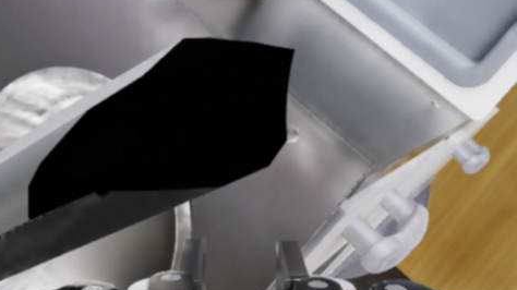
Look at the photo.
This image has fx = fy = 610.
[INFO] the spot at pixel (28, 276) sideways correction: left by 4.0 inches
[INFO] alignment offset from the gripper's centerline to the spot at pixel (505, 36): right by 9.3 inches / up by 3.4 inches
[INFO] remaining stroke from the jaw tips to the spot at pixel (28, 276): 3.7 inches
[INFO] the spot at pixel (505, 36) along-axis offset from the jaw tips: 13.8 inches
